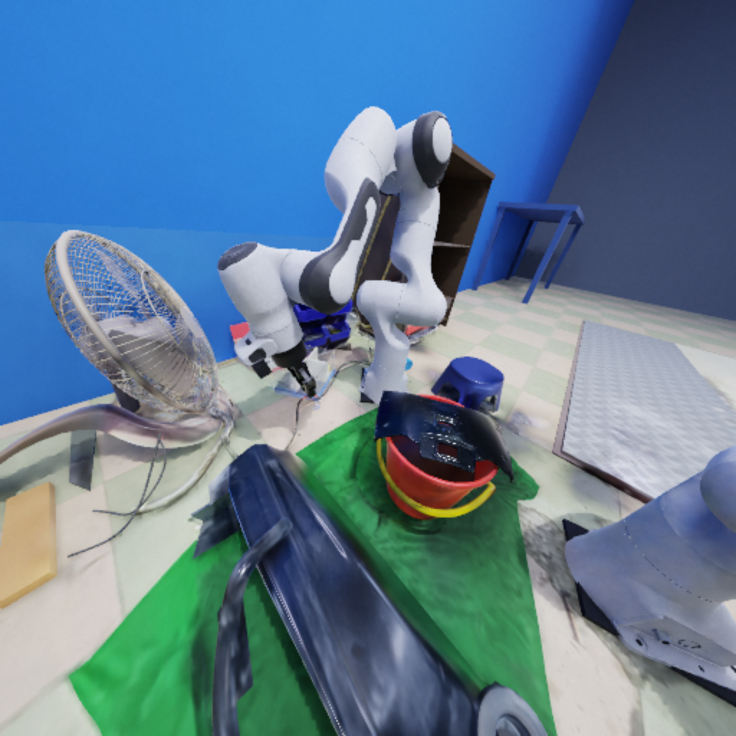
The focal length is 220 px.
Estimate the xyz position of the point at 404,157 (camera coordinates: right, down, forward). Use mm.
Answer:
(78, -448, 475)

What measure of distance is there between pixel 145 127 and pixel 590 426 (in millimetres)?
1533

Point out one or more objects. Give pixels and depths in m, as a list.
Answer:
- plank (36, 557): 0.361 m
- floor fan (114, 348): 0.355 m
- blue plastic stool (472, 370): 0.768 m
- large dark plastic panel (319, 587): 0.281 m

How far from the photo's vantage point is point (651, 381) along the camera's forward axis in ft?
3.70

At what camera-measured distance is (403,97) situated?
38.04 inches

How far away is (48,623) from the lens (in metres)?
0.32

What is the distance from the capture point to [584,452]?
0.67 meters

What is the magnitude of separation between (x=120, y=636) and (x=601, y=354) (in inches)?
82.77

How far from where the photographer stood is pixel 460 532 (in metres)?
0.47

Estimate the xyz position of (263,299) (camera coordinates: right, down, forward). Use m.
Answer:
(-0.171, -0.112, 0.366)

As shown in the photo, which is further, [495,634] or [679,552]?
[495,634]

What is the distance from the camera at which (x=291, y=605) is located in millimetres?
260

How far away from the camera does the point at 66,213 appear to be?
0.50 meters

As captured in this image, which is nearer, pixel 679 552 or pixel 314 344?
pixel 679 552

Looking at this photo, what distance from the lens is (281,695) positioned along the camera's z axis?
289 millimetres

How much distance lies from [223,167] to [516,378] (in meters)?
1.33

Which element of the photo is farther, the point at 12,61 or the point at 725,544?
the point at 12,61

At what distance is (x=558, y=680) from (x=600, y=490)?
0.45 metres
